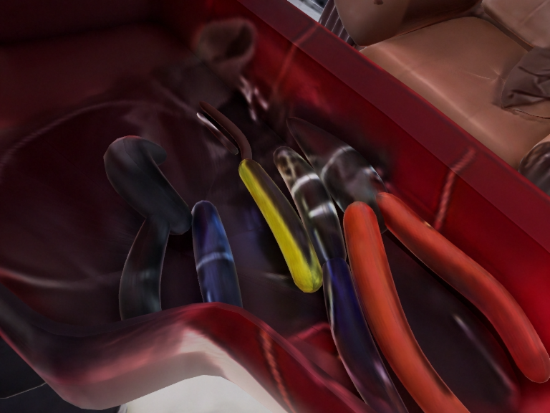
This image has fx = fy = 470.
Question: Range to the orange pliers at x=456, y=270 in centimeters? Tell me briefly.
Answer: 20.2 cm.

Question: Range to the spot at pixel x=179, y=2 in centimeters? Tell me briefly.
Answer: 29.4 cm.

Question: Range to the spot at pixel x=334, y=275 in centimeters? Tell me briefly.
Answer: 20.0 cm.

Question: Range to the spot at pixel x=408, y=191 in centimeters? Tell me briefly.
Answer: 22.1 cm.

